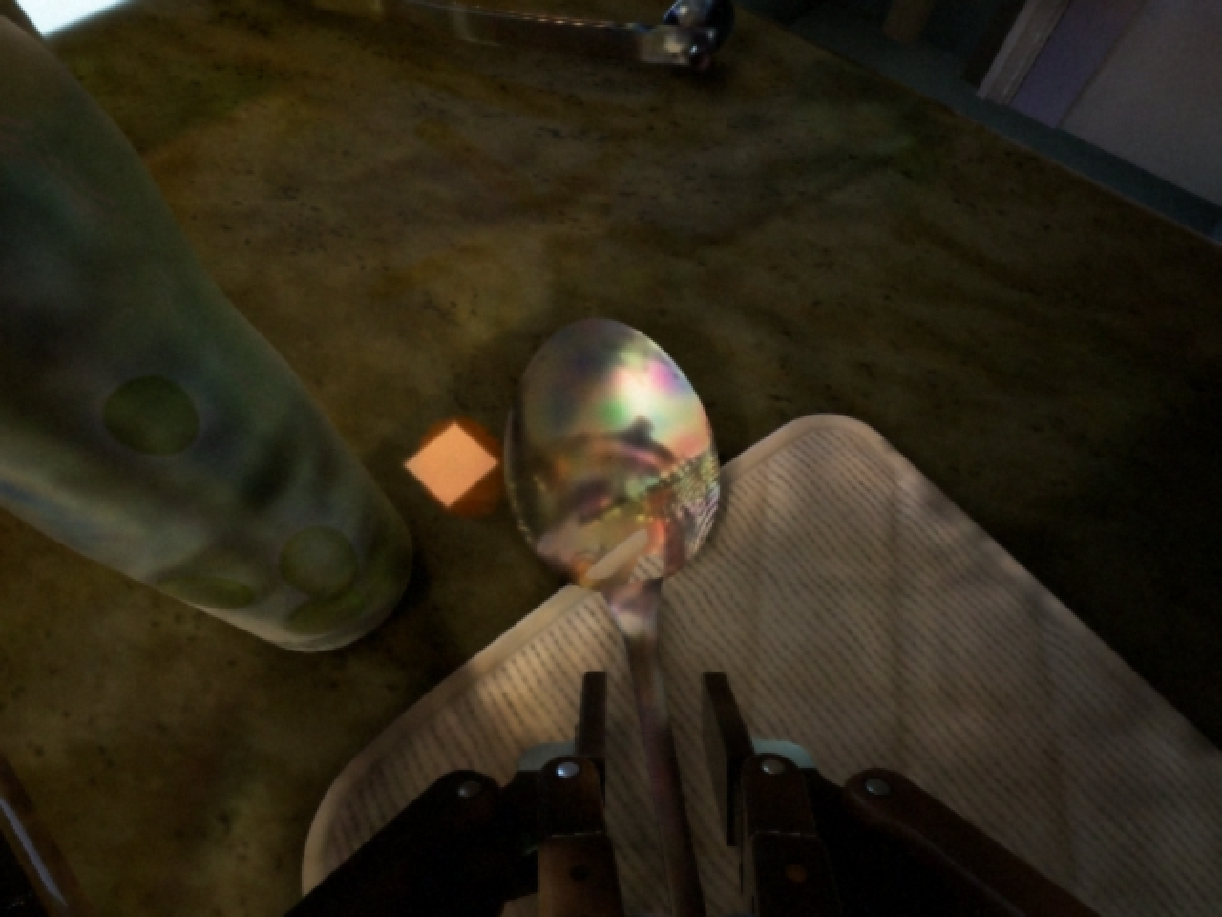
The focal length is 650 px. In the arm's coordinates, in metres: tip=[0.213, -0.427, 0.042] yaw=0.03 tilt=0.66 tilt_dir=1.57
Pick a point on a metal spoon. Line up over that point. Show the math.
Metal spoon: at (667, 457)
Going straight down, the gripper lands at: (651, 706)
Gap right in the picture ≈ 0.006 m
Gap up in the picture ≈ 0.078 m
Picture right, in the arm's axes = (cos(yaw), sin(yaw)) = (cos(0.03), sin(0.03)) = (1.000, 0.030)
Picture up, in the arm's axes = (-sin(yaw), cos(yaw)) = (-0.030, 1.000)
Move = gap right × picture right + gap up × picture up = 0.006 × (1.000, 0.030) + 0.078 × (-0.030, 1.000) = (0.004, 0.078) m
Target = tip + move = (0.213, -0.427) + (0.004, 0.078) = (0.217, -0.349) m
Length of the move = √(0.004² + 0.078²) = 0.078 m
Lined up to begin with (within 0.02 m)? 0.078 ≥ 0.02, so no
